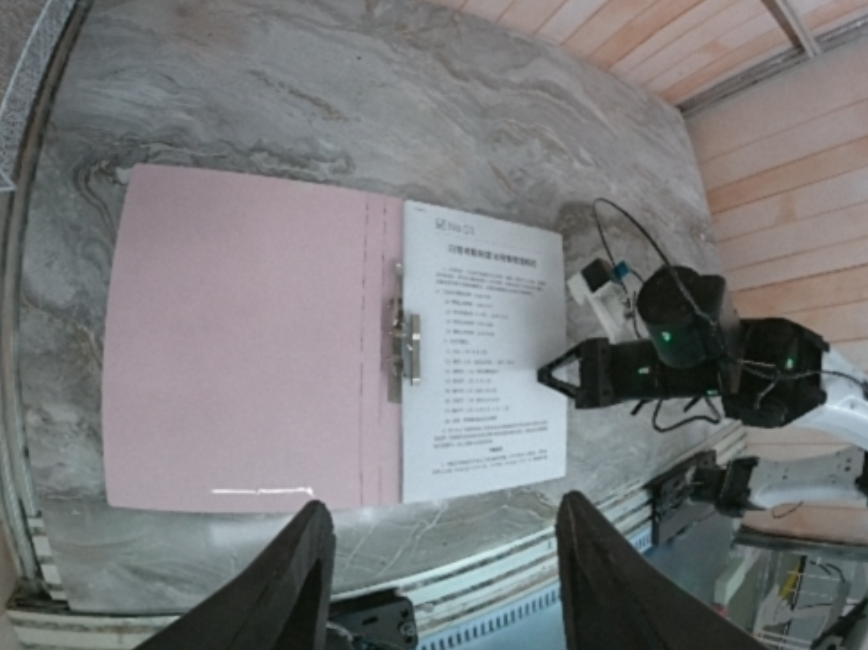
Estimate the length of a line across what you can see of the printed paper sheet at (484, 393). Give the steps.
Physical size ~ 29.7 cm
Opposite edges: (484, 216), (484, 492)
Size in pixels = 492 - 216 = 276 px
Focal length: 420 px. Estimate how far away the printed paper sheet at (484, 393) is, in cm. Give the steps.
Depth = focal length * physical size / size in pixels = 420 * 29.7 / 276 = 45.2 cm
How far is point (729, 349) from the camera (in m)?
0.263
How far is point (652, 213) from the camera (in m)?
0.631
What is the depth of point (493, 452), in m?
0.418
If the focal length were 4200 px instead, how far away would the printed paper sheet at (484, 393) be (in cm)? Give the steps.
Depth = focal length * physical size / size in pixels = 4200 * 29.7 / 276 = 452.0 cm
